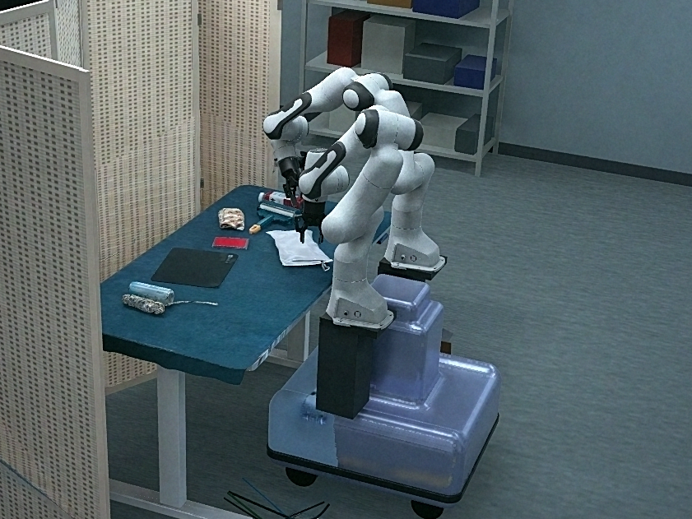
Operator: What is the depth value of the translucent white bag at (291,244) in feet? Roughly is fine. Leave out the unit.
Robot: 14
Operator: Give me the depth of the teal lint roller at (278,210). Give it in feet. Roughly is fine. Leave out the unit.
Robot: 15
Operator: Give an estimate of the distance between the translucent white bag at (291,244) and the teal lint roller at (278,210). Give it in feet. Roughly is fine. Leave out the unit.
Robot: 1
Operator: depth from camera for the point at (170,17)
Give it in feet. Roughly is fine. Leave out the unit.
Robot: 14
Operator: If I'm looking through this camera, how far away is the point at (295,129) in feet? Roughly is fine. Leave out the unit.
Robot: 14
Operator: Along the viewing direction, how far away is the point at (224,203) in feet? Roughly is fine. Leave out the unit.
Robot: 16
